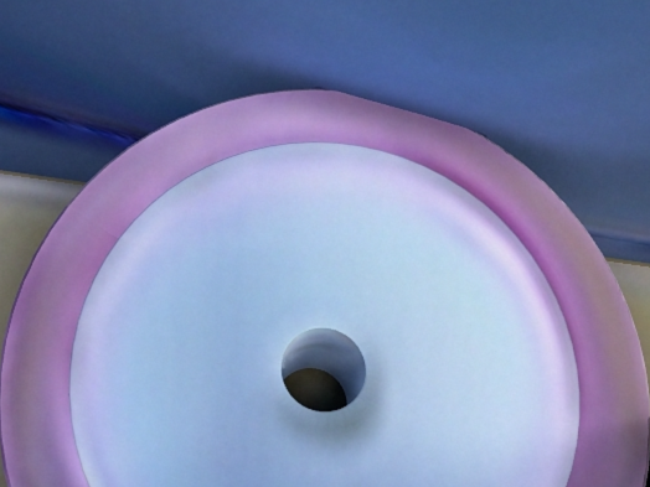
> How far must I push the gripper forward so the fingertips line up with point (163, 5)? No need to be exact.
4 cm
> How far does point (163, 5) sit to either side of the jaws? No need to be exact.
left by 1 cm
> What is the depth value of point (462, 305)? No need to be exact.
11 cm
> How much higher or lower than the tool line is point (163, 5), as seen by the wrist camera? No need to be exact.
up by 4 cm
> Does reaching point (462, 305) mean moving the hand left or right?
right
